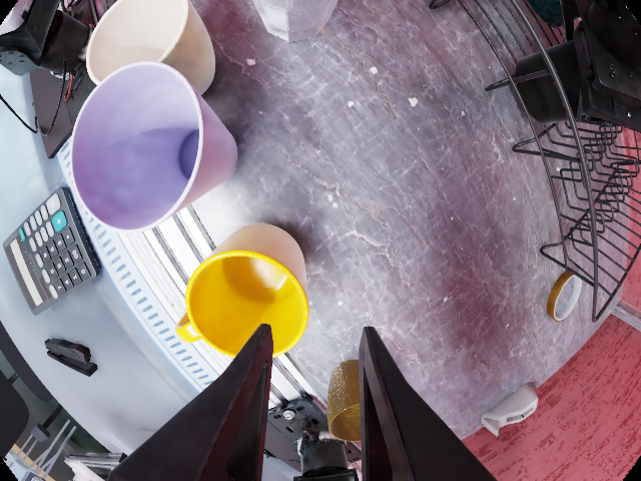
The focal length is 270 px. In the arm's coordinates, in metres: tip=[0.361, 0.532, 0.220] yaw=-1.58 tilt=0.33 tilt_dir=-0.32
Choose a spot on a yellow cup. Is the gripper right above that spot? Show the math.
Yellow cup: at (226, 282)
Spot straight below the gripper: (305, 239)
Error right in the image ≈ -0.074 m
Error up in the image ≈ -0.037 m
Image right, in the arm's axes = (cos(yaw), sin(yaw)) = (cos(-1.58), sin(-1.58)) = (-0.009, -1.000)
Image up, in the arm's axes = (-sin(yaw), cos(yaw)) = (1.000, -0.009)
Move = error right × image right + error up × image up = -0.074 × (-0.009, -1.000) + (-0.037) × (1.000, -0.009) = (-0.036, 0.074) m
Goal = tip + move = (0.361, 0.532) + (-0.036, 0.074) = (0.325, 0.606) m
Length of the move = √((-0.036)² + 0.074²) = 0.082 m
Lined up (within 0.02 m)? 0.082 ≥ 0.02, so no
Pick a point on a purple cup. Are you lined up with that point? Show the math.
Purple cup: at (137, 171)
Spot straight below the gripper: (305, 239)
Error right in the image ≈ -0.127 m
Error up in the image ≈ 0.067 m
Image right, in the arm's axes = (cos(yaw), sin(yaw)) = (cos(-1.58), sin(-1.58)) = (-0.009, -1.000)
Image up, in the arm's axes = (-sin(yaw), cos(yaw)) = (1.000, -0.009)
Move = error right × image right + error up × image up = -0.127 × (-0.009, -1.000) + 0.067 × (1.000, -0.009) = (0.068, 0.126) m
Goal = tip + move = (0.361, 0.532) + (0.068, 0.126) = (0.429, 0.658) m
Length of the move = √(0.068² + 0.126²) = 0.143 m
Lined up (within 0.02 m)? 0.143 ≥ 0.02, so no
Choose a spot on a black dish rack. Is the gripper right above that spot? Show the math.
Black dish rack: at (591, 209)
Spot straight below the gripper: (305, 239)
Error right in the image ≈ 0.237 m
Error up in the image ≈ 0.059 m
Image right, in the arm's axes = (cos(yaw), sin(yaw)) = (cos(-1.58), sin(-1.58)) = (-0.009, -1.000)
Image up, in the arm's axes = (-sin(yaw), cos(yaw)) = (1.000, -0.009)
Move = error right × image right + error up × image up = 0.237 × (-0.009, -1.000) + 0.059 × (1.000, -0.009) = (0.057, -0.238) m
Goal = tip + move = (0.361, 0.532) + (0.057, -0.238) = (0.418, 0.294) m
Length of the move = √(0.057² + (-0.238)²) = 0.245 m
Lined up (within 0.02 m)? 0.245 ≥ 0.02, so no
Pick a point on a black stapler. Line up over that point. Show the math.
Black stapler: at (80, 361)
Spot straight below the gripper: (305, 239)
Error right in the image ≈ -0.334 m
Error up in the image ≈ -0.181 m
Image right, in the arm's axes = (cos(yaw), sin(yaw)) = (cos(-1.58), sin(-1.58)) = (-0.009, -1.000)
Image up, in the arm's axes = (-sin(yaw), cos(yaw)) = (1.000, -0.009)
Move = error right × image right + error up × image up = -0.334 × (-0.009, -1.000) + (-0.181) × (1.000, -0.009) = (-0.178, 0.336) m
Goal = tip + move = (0.361, 0.532) + (-0.178, 0.336) = (0.183, 0.868) m
Length of the move = √((-0.178)² + 0.336²) = 0.380 m
Lined up to begin with (within 0.02 m)? 0.380 ≥ 0.02, so no
